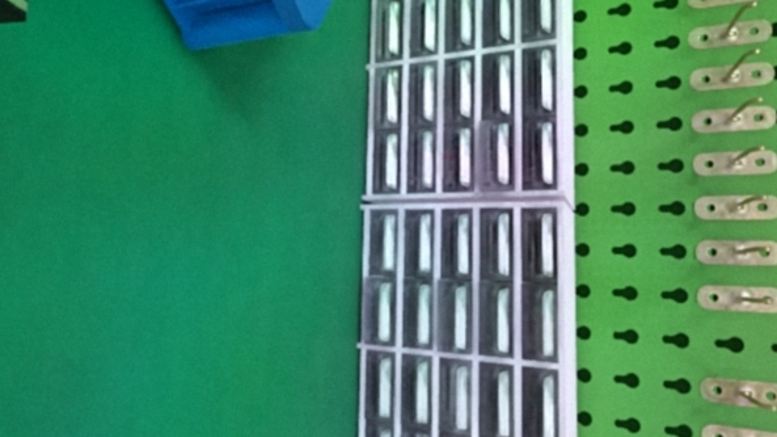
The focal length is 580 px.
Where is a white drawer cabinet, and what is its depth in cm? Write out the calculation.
Pixel: (506, 307)
Endpoints: (357, 343), (574, 343)
Apparent size = 574 - 357 = 217 px
Real size ≈ 22.8 cm
Distance = focal length · real size / apparent size = 580 · 22.8 / 217 = 60.9 cm
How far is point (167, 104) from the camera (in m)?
0.398
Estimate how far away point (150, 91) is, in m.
0.384
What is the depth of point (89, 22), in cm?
34.1
